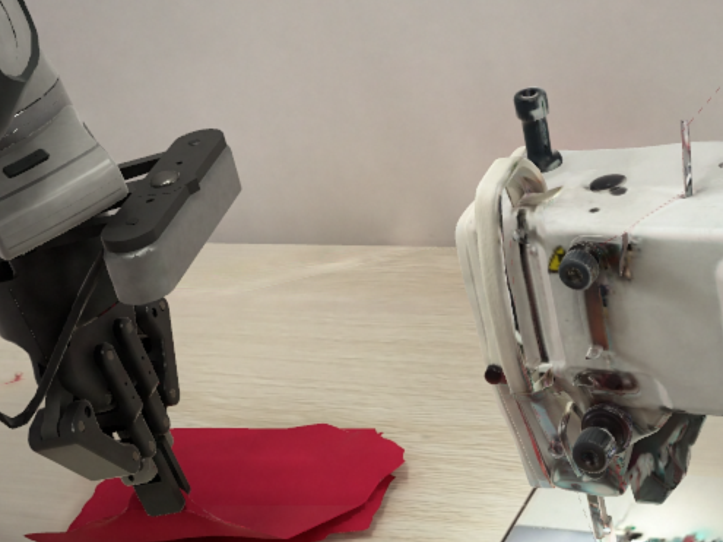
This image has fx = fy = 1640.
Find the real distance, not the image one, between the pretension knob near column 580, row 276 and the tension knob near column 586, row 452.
8.5cm
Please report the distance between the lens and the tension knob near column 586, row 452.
71.0cm
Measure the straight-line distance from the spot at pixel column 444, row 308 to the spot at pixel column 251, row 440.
18.3cm
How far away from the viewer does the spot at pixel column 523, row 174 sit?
70.6cm
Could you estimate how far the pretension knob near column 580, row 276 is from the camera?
67.4cm
